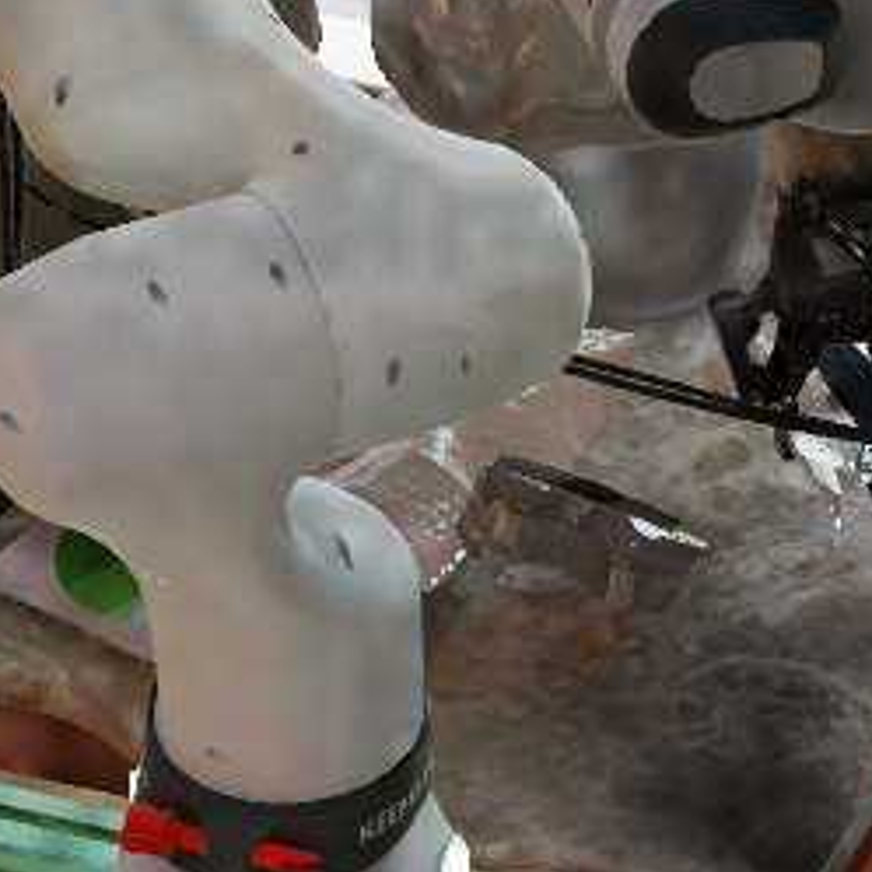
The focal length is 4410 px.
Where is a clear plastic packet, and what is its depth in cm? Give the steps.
Position in the image: (590, 513)
Opposite edges: (470, 499), (689, 568)
Size in pixels = √((689 − 470)² + (568 − 499)²) = 230 px
True size ≈ 12.7 cm
Depth = focal length × true size / size in pixels = 4410 × 12.7 / 230 = 243.5 cm
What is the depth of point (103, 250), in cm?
165.5
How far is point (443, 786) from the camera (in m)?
2.29
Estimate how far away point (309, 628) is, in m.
1.72
